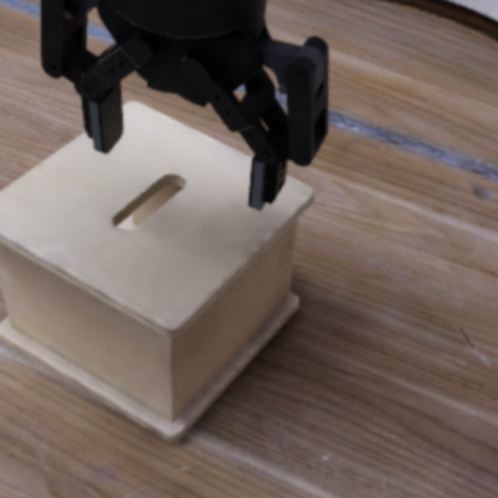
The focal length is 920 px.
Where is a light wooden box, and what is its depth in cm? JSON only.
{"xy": [172, 310], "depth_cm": 50.6}
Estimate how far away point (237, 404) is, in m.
0.606
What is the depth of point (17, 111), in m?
0.776
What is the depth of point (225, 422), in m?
0.595
